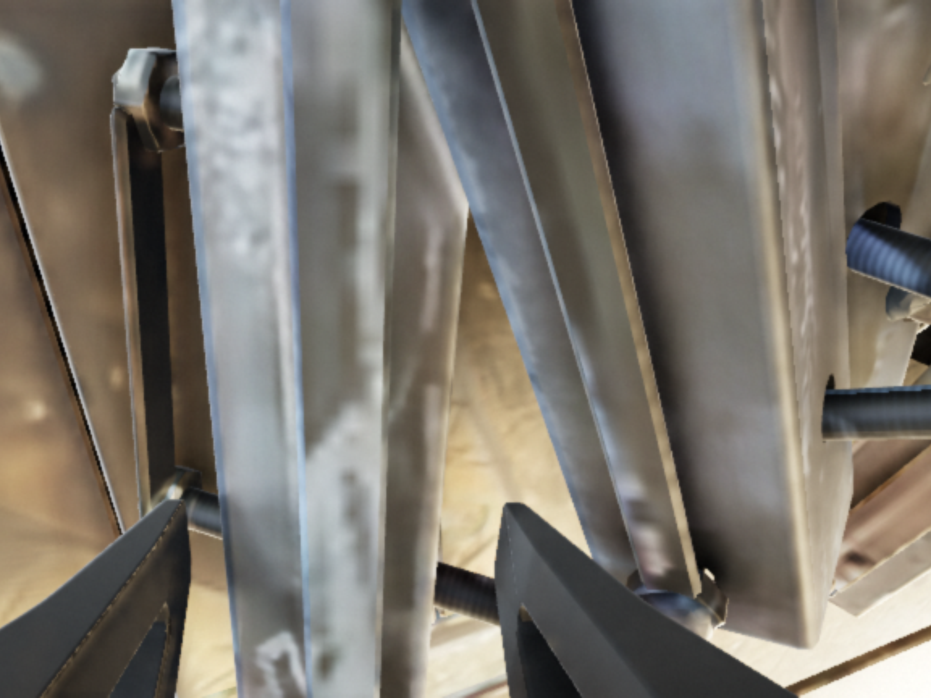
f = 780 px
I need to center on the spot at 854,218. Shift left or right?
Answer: Right
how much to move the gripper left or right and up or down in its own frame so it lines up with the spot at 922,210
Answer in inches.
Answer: 3.3 inches to the right, then 1.7 inches up
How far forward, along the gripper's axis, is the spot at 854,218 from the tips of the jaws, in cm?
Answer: 1.5 centimeters
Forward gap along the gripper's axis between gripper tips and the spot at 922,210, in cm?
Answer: 1.9 centimeters
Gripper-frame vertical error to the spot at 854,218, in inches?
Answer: 1.7 inches up
